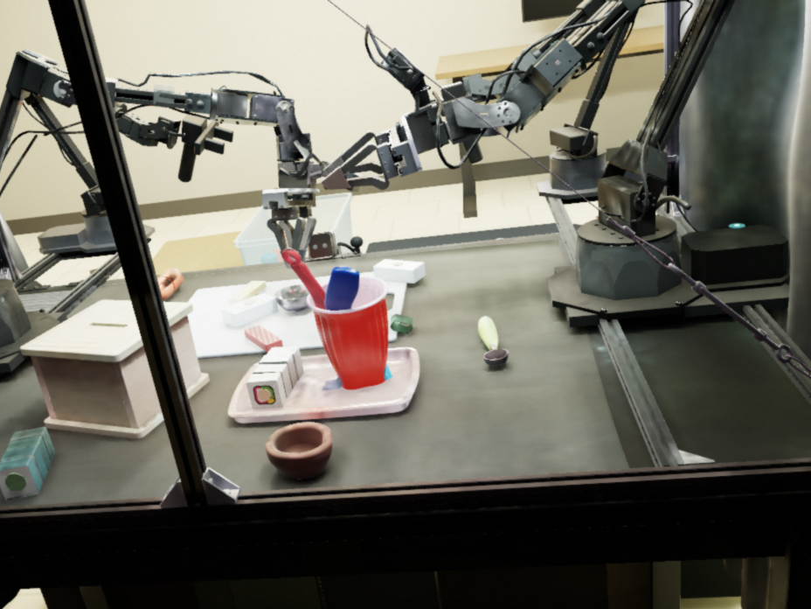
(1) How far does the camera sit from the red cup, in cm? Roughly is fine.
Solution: Relative to the camera, the red cup sits at a depth of 95 cm.
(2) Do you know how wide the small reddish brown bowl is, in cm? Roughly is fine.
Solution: The small reddish brown bowl is approximately 7 cm in width.
